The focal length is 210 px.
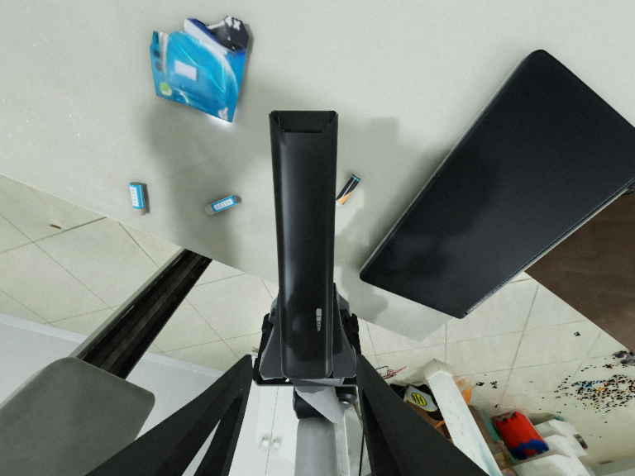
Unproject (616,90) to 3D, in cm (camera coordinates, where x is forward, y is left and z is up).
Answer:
(24.5, -35.4, 17.5)

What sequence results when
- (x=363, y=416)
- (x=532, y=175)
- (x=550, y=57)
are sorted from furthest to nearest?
(x=532, y=175)
(x=550, y=57)
(x=363, y=416)

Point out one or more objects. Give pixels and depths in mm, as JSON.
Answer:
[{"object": "black laptop", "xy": [577, 146], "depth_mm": 249}, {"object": "black remote control", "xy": [290, 121], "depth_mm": 100}, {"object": "blue packet", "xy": [202, 60], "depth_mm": 221}, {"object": "blue battery", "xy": [222, 203], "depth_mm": 303}]

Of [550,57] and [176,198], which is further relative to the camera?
[176,198]

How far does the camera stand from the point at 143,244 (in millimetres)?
1312

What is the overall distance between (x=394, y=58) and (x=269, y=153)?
180 millimetres

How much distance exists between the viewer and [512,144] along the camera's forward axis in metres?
0.248

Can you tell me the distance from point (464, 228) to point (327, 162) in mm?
294

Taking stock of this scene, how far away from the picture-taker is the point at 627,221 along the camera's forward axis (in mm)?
561

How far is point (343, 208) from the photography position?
1.055ft

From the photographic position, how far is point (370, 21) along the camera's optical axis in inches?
8.48

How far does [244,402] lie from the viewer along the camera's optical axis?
0.097 meters

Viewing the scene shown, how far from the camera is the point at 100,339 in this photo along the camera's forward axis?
43.5 centimetres

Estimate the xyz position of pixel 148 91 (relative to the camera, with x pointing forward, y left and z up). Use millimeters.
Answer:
(246, 201, 175)

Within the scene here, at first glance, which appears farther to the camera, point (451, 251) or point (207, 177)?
point (451, 251)

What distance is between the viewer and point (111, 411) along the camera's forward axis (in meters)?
0.314

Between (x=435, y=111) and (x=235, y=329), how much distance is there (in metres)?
1.943

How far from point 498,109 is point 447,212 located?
126 millimetres
